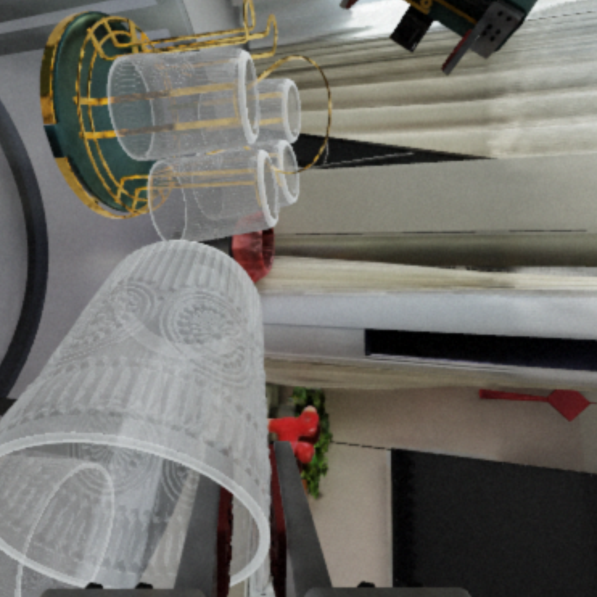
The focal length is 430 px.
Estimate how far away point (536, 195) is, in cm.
141.0
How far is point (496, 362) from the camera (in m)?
1.406
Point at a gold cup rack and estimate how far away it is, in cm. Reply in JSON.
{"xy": [69, 174], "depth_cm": 36.5}
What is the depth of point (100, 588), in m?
0.068
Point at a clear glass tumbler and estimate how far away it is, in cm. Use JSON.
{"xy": [187, 100], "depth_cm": 29.2}
